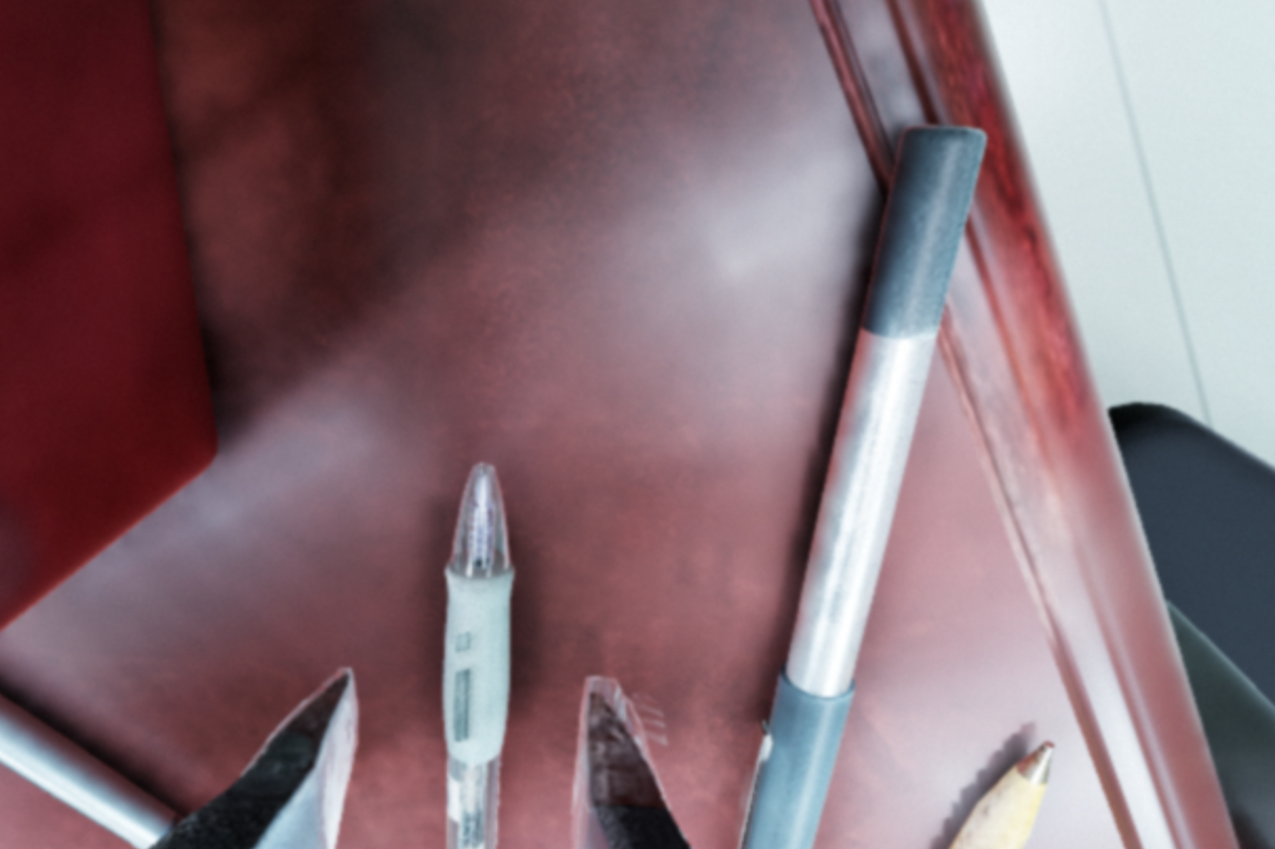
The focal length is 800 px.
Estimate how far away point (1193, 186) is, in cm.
68.8
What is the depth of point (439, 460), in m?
0.12
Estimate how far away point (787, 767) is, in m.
0.13
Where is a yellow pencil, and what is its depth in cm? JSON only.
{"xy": [999, 843], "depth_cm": 13.2}
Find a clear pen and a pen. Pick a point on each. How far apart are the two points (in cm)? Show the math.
Clear pen: pixel (471, 677), depth: about 13.0 cm
Pen: pixel (837, 626), depth: about 11.6 cm
Offset in the image plane: about 5.6 cm
Depth offset = 13.0 - 11.6 = 1.4 cm
Straight-line distance = sqrt(offset in the image plane^2 + depth offset^2) = sqrt(5.6^2 + 1.4^2) = 5.8 cm
